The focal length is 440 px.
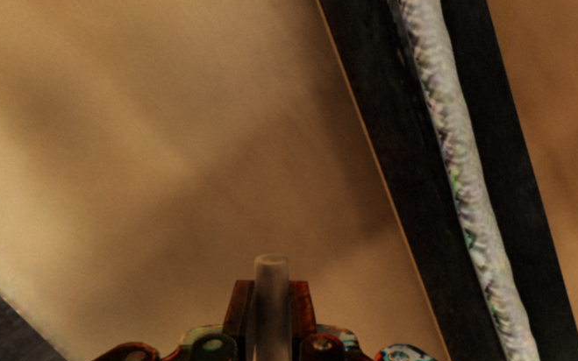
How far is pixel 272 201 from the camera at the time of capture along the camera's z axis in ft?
0.863

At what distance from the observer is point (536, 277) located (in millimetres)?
224

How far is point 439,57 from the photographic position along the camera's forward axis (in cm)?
18.2

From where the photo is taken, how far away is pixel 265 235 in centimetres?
26.7

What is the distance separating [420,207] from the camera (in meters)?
0.209

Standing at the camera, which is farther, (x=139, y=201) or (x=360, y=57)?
(x=139, y=201)

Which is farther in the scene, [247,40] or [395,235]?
[395,235]

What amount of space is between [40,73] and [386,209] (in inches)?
8.25

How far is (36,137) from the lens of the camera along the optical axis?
0.244 meters

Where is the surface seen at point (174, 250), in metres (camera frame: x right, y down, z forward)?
(-0.068, 0.042, 0.265)

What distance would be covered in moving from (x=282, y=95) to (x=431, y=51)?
0.301ft

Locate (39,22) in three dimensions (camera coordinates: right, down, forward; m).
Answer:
(-0.132, -0.083, 0.231)

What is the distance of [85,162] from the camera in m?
0.249

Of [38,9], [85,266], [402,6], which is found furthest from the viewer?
[85,266]

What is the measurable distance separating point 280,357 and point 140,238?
0.141 m

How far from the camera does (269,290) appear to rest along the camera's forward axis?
0.147 meters

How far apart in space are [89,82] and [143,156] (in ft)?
0.160
